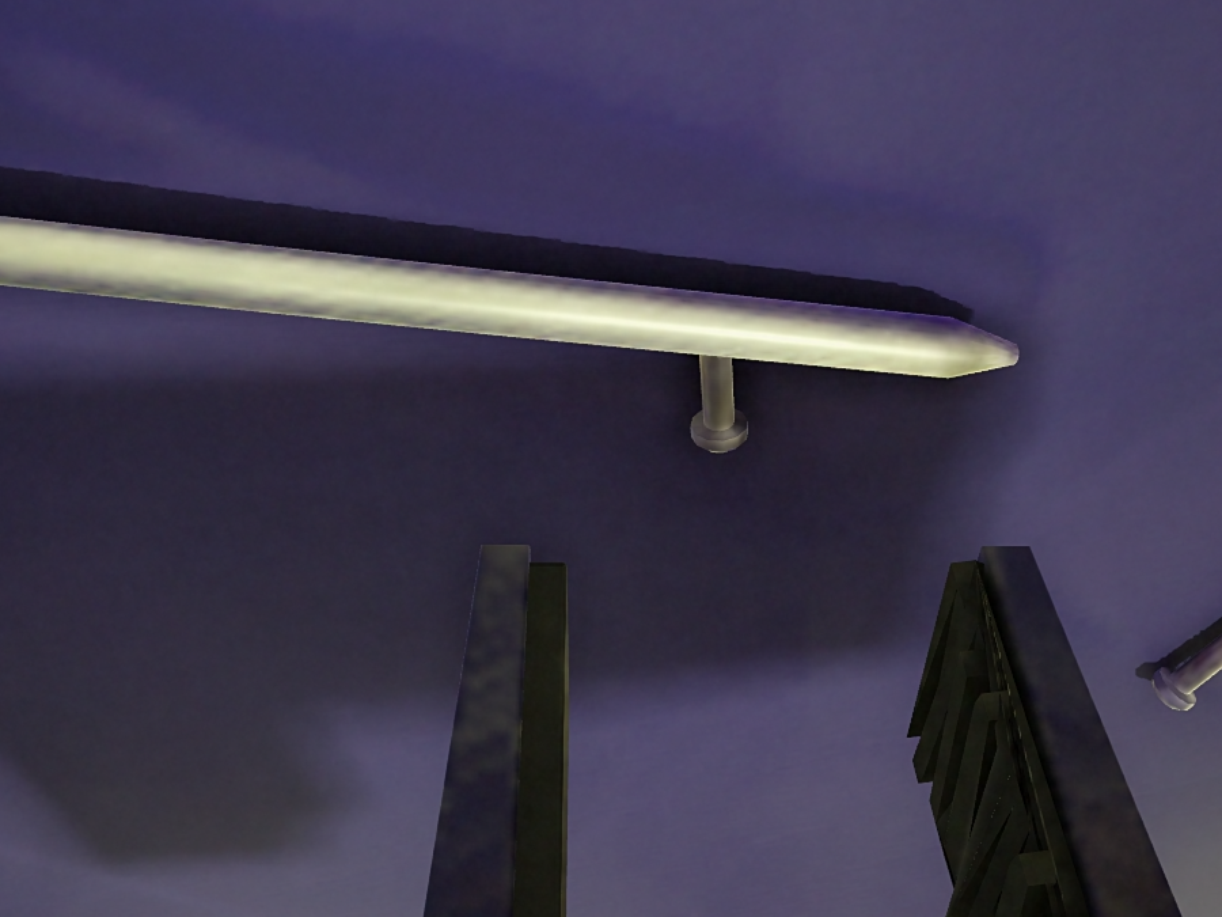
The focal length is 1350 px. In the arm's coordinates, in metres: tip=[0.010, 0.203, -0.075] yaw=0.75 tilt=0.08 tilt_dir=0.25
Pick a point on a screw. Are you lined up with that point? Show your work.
Screw: pixel (731, 428)
Where the gripper would land: (715, 467)
Gap right in the picture ≈ 0.000 m
Gap up in the picture ≈ 0.008 m
Picture right, in the arm's axes = (cos(yaw), sin(yaw)) = (cos(0.75), sin(0.75)) = (0.732, 0.682)
Picture up, in the arm's axes = (-sin(yaw), cos(yaw)) = (-0.682, 0.732)
Move = gap right × picture right + gap up × picture up = 0.000 × (0.732, 0.682) + 0.008 × (-0.682, 0.732) = (-0.005, 0.006) m
Target = tip + move = (0.010, 0.203) + (-0.005, 0.006) = (0.005, 0.209) m
Distance to move = √((-0.005)² + 0.006²) = 0.008 m
Lined up (within 0.02 m)? 0.008 < 0.02, so yes
